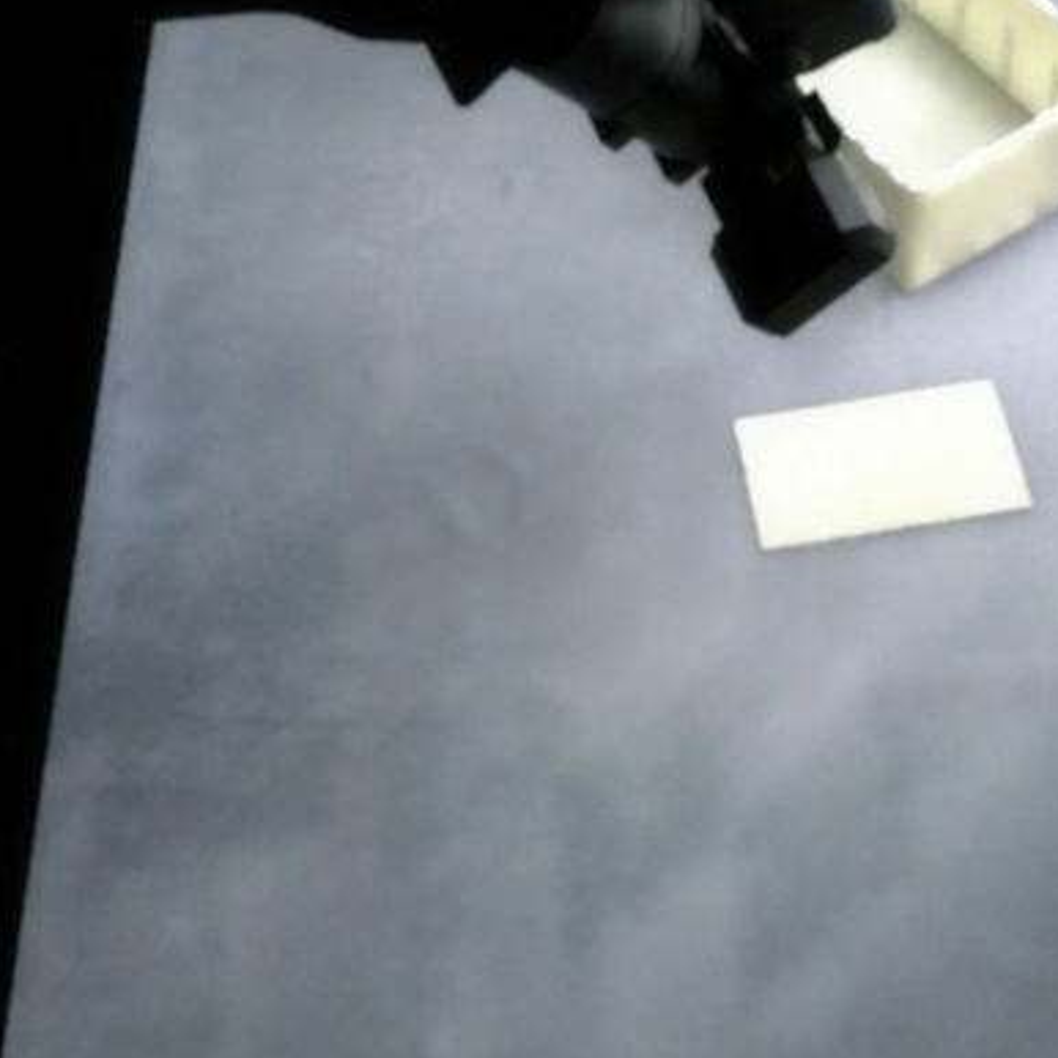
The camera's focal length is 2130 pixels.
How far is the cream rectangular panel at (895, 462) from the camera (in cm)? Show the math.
True size ≈ 11.2 cm
Edge pixels: (748, 486), (1010, 444)
Apparent size = √((1010 − 748)² + (486 − 444)²) = 265 px
Distance = focal length × true size ÷ apparent size = 2130 × 11.2 ÷ 265 = 90.0 cm
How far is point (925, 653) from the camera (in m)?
0.853
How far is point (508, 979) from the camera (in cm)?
79.4
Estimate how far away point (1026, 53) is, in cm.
98.9
